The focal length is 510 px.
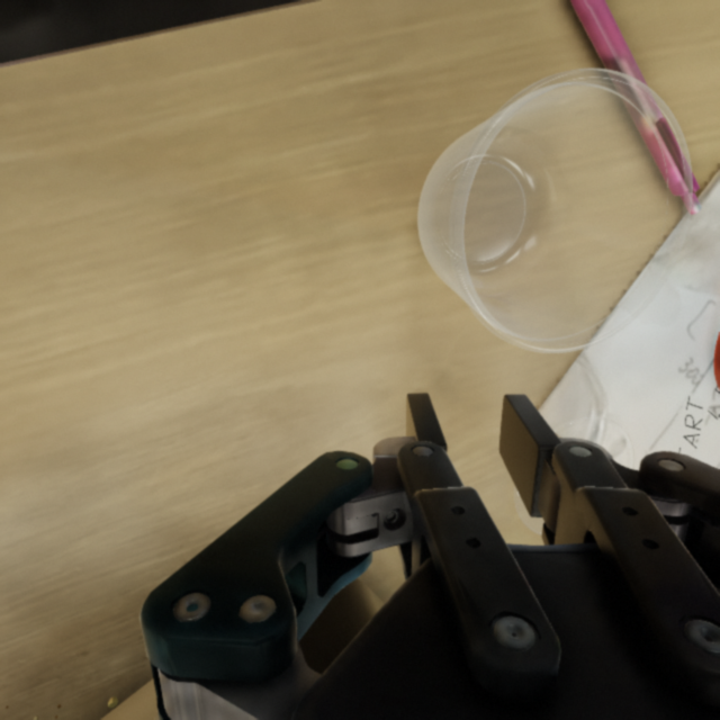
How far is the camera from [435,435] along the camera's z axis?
0.14 metres

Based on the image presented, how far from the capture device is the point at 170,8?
79.0cm

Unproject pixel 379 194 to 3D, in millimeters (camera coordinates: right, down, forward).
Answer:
(8, -71, 220)

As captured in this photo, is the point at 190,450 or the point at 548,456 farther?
the point at 190,450

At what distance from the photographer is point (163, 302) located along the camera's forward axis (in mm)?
210

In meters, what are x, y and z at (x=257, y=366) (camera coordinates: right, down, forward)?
(-0.046, 0.003, 0.229)

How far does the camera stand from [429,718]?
0.06 metres

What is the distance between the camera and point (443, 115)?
0.22 m

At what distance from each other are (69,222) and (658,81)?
0.870 ft

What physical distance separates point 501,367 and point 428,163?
10.8 cm

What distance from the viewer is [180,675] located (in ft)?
0.24

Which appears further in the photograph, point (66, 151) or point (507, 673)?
point (66, 151)

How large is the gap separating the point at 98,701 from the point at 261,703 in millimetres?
257

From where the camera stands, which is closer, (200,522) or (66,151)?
(66,151)

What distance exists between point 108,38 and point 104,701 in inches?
34.68

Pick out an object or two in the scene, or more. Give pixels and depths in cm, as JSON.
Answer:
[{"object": "clear plastic cup", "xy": [582, 182], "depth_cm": 21.9}]

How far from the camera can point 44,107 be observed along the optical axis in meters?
0.18

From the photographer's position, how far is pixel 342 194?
0.709 ft
